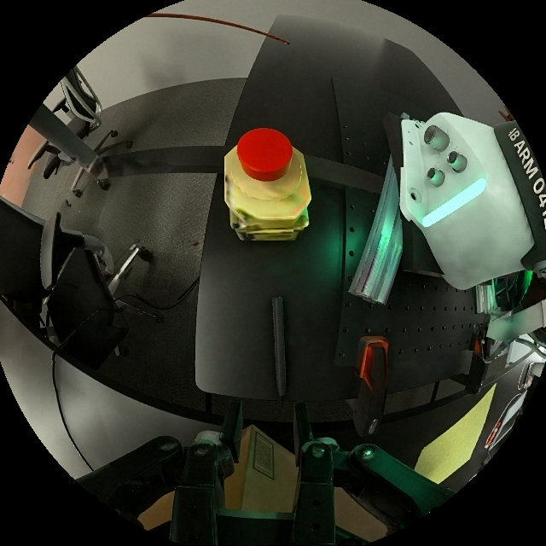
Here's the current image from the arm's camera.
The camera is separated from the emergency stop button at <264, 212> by 13 cm.
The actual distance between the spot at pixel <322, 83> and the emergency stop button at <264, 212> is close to 32 cm.
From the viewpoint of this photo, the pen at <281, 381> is 17 cm away.
